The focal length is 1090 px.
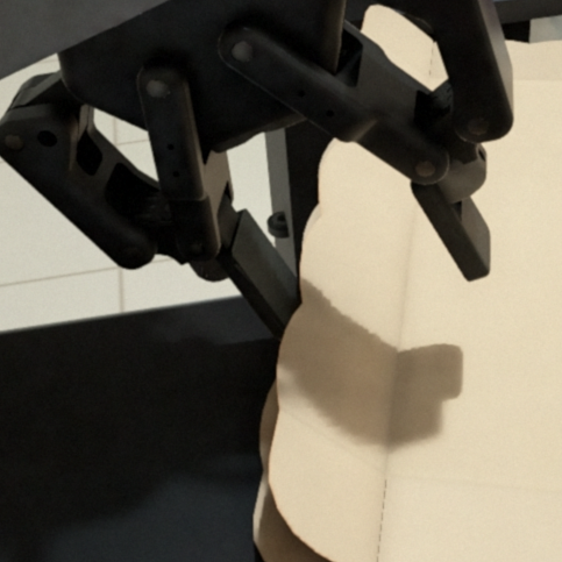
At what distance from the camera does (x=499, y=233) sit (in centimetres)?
38.5

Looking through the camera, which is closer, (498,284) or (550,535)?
(550,535)

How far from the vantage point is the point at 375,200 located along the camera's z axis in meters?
0.386

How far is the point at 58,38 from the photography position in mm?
181

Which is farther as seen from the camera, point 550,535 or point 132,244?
point 132,244

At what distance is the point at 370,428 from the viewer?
1.042 ft

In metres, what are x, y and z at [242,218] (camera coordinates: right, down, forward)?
(-0.012, -0.019, 0.328)

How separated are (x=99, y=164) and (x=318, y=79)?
0.083 meters

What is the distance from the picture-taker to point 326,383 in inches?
12.47

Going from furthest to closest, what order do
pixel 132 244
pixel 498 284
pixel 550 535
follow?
pixel 498 284
pixel 132 244
pixel 550 535

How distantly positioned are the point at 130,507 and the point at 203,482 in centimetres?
2.1

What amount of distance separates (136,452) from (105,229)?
0.067 meters

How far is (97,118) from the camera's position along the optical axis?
199.1 centimetres

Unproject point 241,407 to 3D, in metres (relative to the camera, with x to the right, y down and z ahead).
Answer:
(-0.012, 0.038, 0.340)

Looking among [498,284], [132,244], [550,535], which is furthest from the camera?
[498,284]

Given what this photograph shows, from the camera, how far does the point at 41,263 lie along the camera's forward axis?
66.98 inches

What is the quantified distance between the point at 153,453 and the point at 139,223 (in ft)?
0.223

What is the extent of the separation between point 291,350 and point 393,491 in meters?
0.047

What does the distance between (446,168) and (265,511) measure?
4.17 inches

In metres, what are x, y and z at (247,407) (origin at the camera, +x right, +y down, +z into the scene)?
(-0.010, 0.038, 0.339)

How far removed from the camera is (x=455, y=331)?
0.351 meters

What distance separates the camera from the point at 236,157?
1864mm
